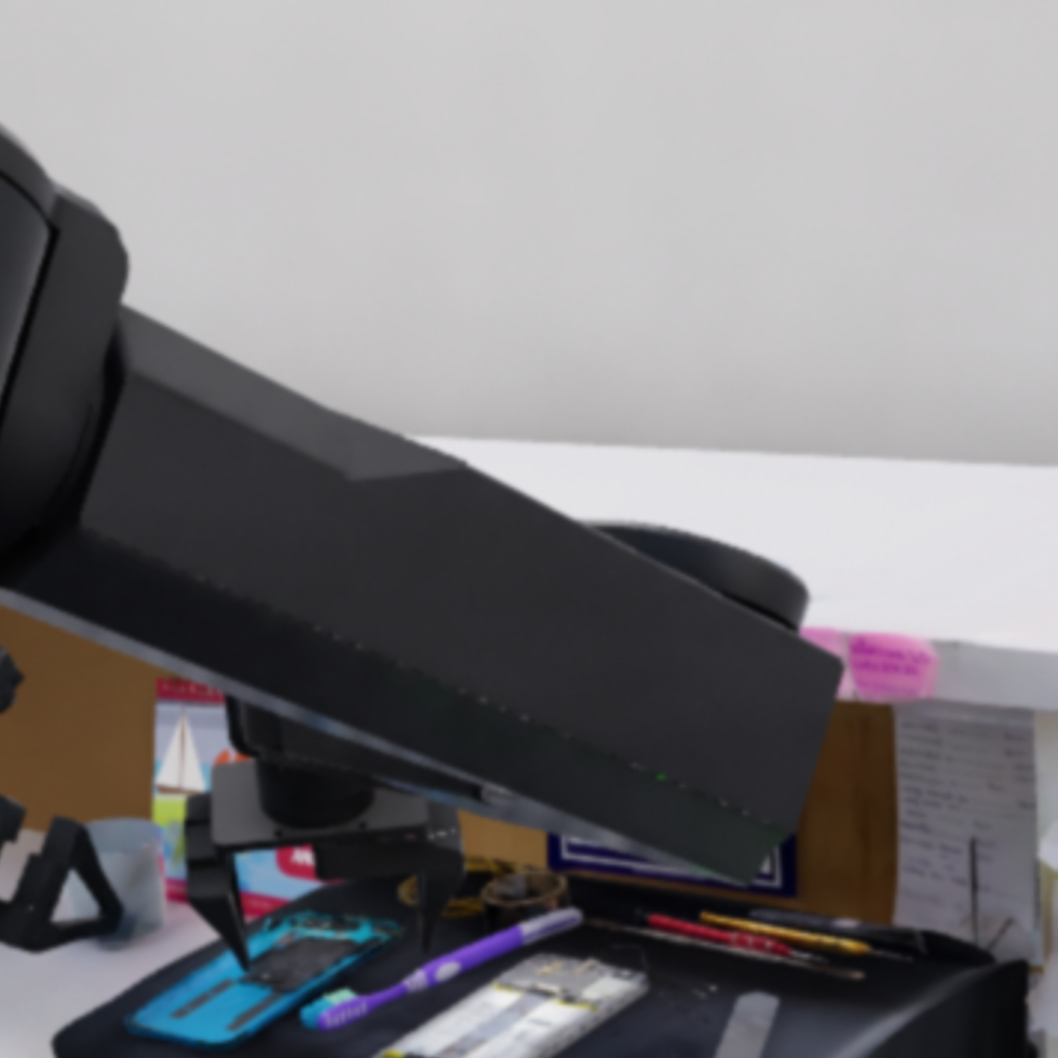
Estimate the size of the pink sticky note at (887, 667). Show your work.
True size ≈ 3.8 cm
Opposite edges: (849, 667), (930, 667)
Size in the image = 930 - 849 = 81 px
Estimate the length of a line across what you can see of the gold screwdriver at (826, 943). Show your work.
True size ≈ 10.9 cm
Opposite edges: (701, 918), (905, 959)
Size in the image = sqrt((905 - 701)^2 + (959 - 918)^2) = 208 px
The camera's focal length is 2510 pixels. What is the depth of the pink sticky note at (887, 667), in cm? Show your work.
Depth = focal length * true size / size in the image = 2510 * 3.8 / 81 = 117.8 cm
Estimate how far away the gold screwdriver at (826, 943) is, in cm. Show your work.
Depth = focal length * true size / size in the image = 2510 * 10.9 / 208 = 131.5 cm
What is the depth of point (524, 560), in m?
0.762
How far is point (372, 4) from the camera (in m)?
1.718
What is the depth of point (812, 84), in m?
1.521
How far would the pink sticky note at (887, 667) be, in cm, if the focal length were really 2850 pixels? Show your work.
Depth = focal length * true size / size in the image = 2850 * 3.8 / 81 = 133.7 cm
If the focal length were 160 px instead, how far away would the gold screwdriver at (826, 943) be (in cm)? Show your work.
Depth = focal length * true size / size in the image = 160 * 10.9 / 208 = 8.4 cm
